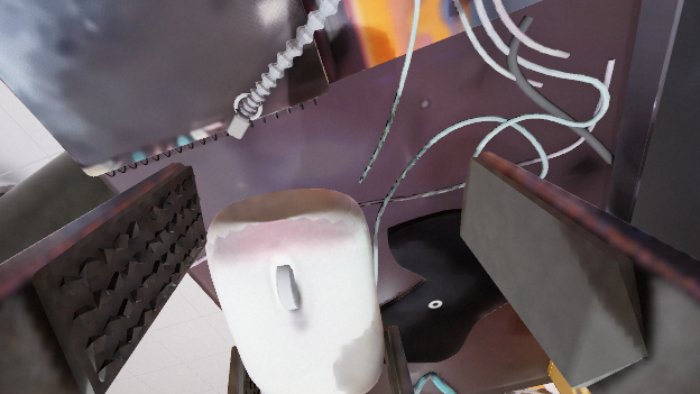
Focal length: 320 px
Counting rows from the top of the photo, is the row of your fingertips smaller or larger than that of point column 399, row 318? The row number is smaller for the fingertips.
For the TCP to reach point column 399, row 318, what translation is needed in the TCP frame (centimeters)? In the tool frame, point column 399, row 318 is offset from the fingertips by 7.1 cm right, 20.8 cm down and 17.1 cm forward.
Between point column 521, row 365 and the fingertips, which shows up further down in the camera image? Point column 521, row 365 is further down in the camera image.
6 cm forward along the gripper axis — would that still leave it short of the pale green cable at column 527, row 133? yes
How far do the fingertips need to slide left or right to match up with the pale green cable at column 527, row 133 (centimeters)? Lining my fingers up with the pale green cable at column 527, row 133 takes a sideways move of 13.8 cm right.
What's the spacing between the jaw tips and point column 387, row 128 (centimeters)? Straight-line range from the fingertips to point column 387, row 128: 14.3 cm.
